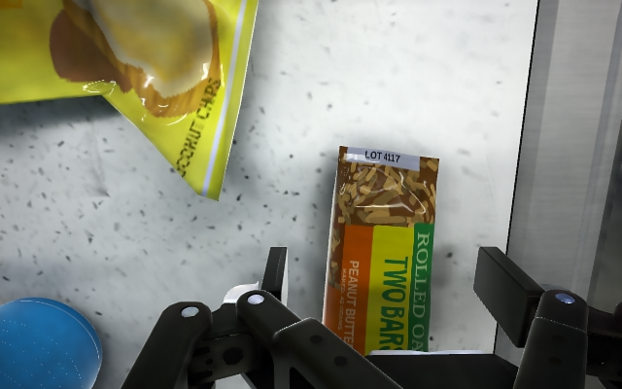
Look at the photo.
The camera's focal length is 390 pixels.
Seen from the camera, the spot at pixel column 475, row 92 lies at a depth of 6.3 in.
Checking the spot at pixel column 136, row 380 against the spot at pixel column 604, row 157, the one with less depth is the spot at pixel column 136, row 380.
Comparing how far the spot at pixel column 246, row 64 and the spot at pixel column 9, row 198 are from the camera, the nearer is the spot at pixel column 246, row 64.
